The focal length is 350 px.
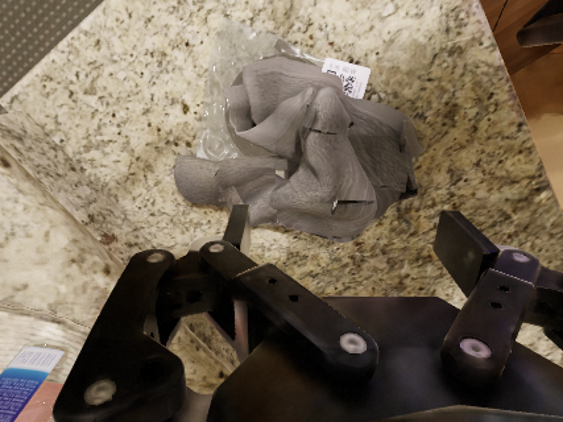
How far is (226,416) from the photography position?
0.215 ft

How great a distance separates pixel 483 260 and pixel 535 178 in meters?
0.40

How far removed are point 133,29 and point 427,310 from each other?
403 millimetres

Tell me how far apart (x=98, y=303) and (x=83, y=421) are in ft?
1.18

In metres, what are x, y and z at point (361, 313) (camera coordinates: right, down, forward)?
(0.021, 0.027, 0.091)

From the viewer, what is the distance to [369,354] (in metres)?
0.07

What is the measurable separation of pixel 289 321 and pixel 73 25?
1396 mm

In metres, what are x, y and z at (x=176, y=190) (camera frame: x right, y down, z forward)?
(-0.135, -0.026, 0.444)

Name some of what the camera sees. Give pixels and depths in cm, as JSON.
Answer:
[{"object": "clear plastic bag", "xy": [224, 140], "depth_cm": 40.0}, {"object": "grey towel", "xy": [319, 168], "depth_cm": 31.6}]

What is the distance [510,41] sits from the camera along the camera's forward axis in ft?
3.73

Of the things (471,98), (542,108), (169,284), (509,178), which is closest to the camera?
(169,284)

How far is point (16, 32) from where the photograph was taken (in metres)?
1.13

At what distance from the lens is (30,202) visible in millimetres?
331

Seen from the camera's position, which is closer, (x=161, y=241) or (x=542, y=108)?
(x=161, y=241)

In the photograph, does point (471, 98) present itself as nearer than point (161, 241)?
Yes

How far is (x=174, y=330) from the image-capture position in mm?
113

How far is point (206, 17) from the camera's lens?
0.36 meters

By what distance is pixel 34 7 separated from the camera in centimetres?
110.3
